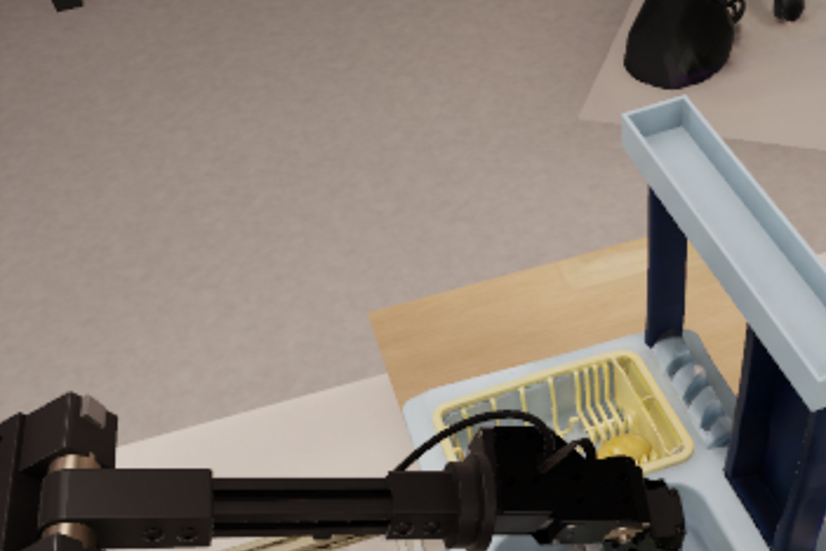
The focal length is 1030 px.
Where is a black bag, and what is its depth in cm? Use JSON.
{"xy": [688, 34], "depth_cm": 235.0}
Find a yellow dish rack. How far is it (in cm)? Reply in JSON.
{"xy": [655, 427], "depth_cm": 72.6}
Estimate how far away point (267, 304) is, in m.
2.038
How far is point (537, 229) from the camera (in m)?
2.120
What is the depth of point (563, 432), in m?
0.785
